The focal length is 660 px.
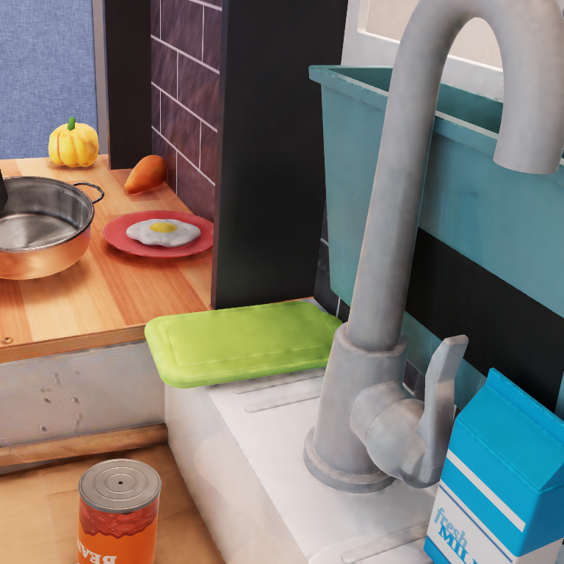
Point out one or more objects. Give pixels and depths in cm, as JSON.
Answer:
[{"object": "yellow pepper", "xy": [70, 136], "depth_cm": 69.7}, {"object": "silver metal pot", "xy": [62, 224], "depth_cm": 51.5}, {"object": "tap lever", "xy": [396, 451], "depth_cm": 27.8}, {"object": "green tray", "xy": [207, 346], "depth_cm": 40.7}, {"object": "tap spout", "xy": [526, 120], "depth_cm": 18.2}, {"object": "orange carrot", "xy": [152, 178], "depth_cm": 66.8}]

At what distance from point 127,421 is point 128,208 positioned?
230mm

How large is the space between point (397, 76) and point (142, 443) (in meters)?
0.332

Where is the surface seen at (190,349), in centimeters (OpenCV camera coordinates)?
(-5.6, 4.1, 40.4)

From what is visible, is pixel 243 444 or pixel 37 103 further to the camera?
pixel 37 103

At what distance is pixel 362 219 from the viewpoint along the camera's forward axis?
348 millimetres

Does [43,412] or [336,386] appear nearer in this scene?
[336,386]

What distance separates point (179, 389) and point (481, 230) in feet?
0.810

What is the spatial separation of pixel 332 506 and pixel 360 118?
18.6cm

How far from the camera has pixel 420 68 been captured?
246 millimetres

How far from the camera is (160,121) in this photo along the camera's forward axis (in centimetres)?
68.8

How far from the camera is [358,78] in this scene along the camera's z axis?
1.179ft

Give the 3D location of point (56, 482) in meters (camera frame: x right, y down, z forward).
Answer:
(-0.154, 0.137, 0.453)

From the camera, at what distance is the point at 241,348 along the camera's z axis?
409mm

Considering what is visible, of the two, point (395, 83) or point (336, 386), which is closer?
point (395, 83)

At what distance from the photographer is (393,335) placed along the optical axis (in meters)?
0.299

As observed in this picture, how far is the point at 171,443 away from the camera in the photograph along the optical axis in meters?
0.480

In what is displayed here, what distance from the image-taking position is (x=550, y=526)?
241 millimetres
